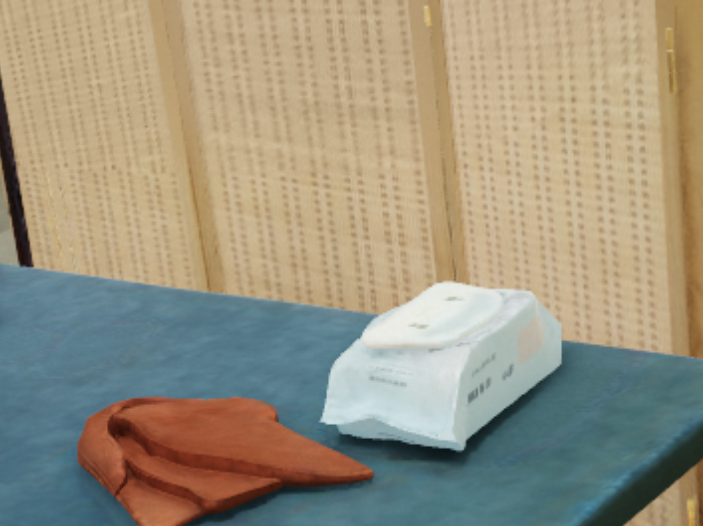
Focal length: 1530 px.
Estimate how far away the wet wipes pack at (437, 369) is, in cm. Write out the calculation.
Actual size ≈ 10.7 cm
Edges: (388, 312), (485, 424)
Size in pixels = sqrt((485 - 388)^2 + (424 - 312)^2) = 148 px
Distance from the camera = focal length * actual size / size in pixels = 1530 * 10.7 / 148 = 110.6 cm
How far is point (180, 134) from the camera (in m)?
2.249
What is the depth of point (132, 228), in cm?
241.0
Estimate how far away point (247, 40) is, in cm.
207.1
